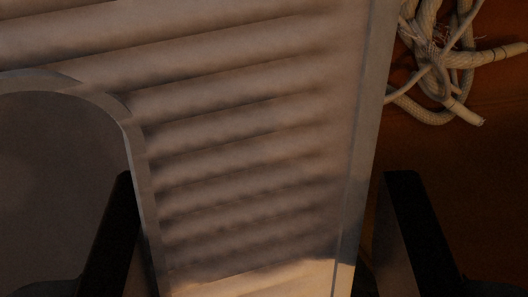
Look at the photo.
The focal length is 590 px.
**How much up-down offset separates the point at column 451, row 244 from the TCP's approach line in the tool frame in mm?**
down: 275

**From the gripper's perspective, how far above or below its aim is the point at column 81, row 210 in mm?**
down: 118

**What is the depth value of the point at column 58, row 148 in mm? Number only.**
343

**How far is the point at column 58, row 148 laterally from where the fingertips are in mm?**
left: 121

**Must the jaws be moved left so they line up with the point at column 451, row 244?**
Nope

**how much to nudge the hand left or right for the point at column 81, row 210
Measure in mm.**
left: 97

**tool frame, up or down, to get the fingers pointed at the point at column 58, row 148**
down

